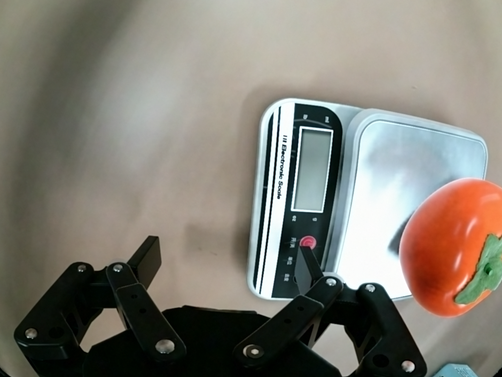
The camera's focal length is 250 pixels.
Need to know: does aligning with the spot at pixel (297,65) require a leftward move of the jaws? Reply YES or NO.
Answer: NO
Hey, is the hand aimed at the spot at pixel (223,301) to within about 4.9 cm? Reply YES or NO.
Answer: NO
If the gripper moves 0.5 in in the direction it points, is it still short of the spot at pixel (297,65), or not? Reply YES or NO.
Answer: YES
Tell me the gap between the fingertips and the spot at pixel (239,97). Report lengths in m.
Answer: 0.102 m
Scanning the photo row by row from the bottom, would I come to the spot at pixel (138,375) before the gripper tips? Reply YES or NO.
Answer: YES
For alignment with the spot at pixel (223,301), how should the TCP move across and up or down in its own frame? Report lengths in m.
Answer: left 0.007 m, down 0.067 m
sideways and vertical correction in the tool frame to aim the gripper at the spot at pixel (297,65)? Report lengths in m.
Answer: right 0.047 m, up 0.124 m
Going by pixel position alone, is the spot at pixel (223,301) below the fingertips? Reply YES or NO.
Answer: YES
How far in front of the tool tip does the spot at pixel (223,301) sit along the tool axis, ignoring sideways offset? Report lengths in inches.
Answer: 0.9 in
